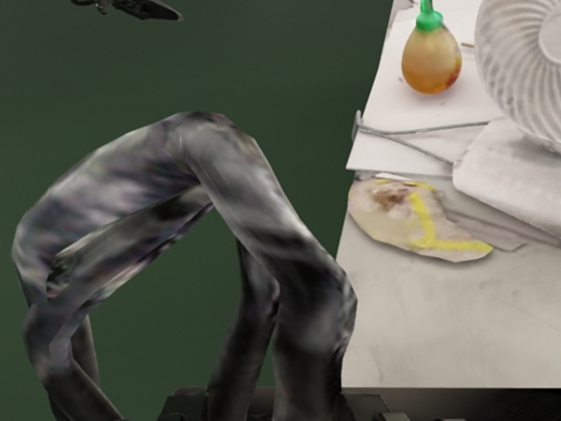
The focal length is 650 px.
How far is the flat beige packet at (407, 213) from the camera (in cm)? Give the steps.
Actual span ~ 11.4 cm
Edges: (348, 194), (470, 234)
Apparent span = sqrt((470 - 348)**2 + (234 - 194)**2) = 128 px
Distance from the camera = focal length * actual span / apparent span = 650 * 11.4 / 128 = 57.9 cm
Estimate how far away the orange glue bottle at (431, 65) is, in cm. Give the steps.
Actual span ~ 6.9 cm
Edges: (428, 30), (434, 94)
Apparent span = sqrt((434 - 428)**2 + (94 - 30)**2) = 64 px
Distance from the camera = focal length * actual span / apparent span = 650 * 6.9 / 64 = 70.1 cm
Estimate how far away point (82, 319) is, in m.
0.203
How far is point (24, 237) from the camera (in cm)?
18.4
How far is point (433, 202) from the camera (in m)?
0.554
